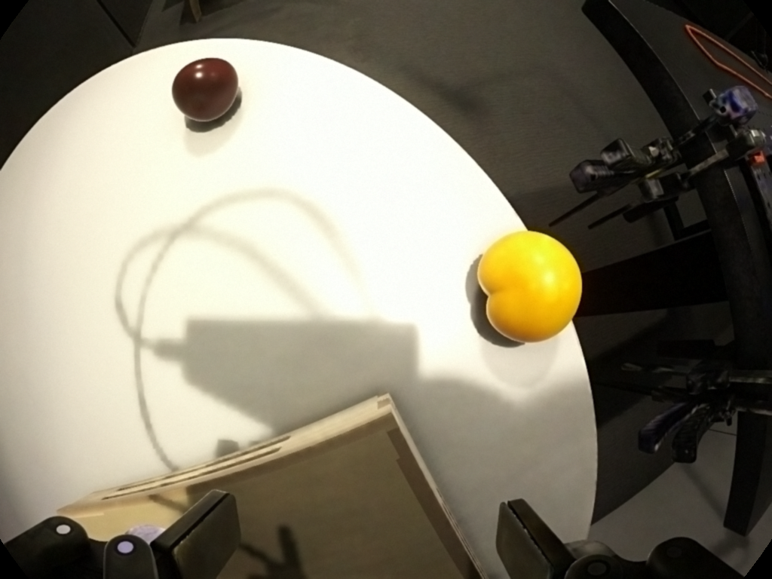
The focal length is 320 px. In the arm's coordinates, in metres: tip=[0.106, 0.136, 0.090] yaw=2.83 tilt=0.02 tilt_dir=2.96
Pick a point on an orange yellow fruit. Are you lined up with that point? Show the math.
Orange yellow fruit: pixel (542, 306)
Spot straight below the gripper: (369, 471)
Offset right in the image ≈ 0.083 m
Offset up in the image ≈ 0.074 m
Image right, in the arm's axes = (cos(yaw), sin(yaw)) = (cos(2.83), sin(2.83)) = (-0.952, 0.307)
Image up, in the arm's axes = (-sin(yaw), cos(yaw)) = (-0.307, -0.952)
Move = offset right × image right + offset up × image up = 0.083 × (-0.952, 0.307) + 0.074 × (-0.307, -0.952) = (-0.102, -0.045) m
Target = tip + move = (0.106, 0.136) + (-0.102, -0.045) = (0.004, 0.091) m
Length of the move = √((-0.102)² + (-0.045)²) = 0.111 m
Lined up (within 0.02 m)? 0.111 ≥ 0.02, so no
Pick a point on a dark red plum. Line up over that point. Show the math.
Dark red plum: pixel (198, 83)
Spot straight below the gripper: (369, 471)
Offset right in the image ≈ -0.123 m
Offset up in the image ≈ 0.228 m
Image right, in the arm's axes = (cos(yaw), sin(yaw)) = (cos(2.83), sin(2.83)) = (-0.952, 0.307)
Image up, in the arm's axes = (-sin(yaw), cos(yaw)) = (-0.307, -0.952)
Move = offset right × image right + offset up × image up = -0.123 × (-0.952, 0.307) + 0.228 × (-0.307, -0.952) = (0.047, -0.255) m
Target = tip + move = (0.106, 0.136) + (0.047, -0.255) = (0.153, -0.119) m
Length of the move = √(0.047² + (-0.255)²) = 0.259 m
Already lined up (within 0.02 m)? 0.259 ≥ 0.02, so no
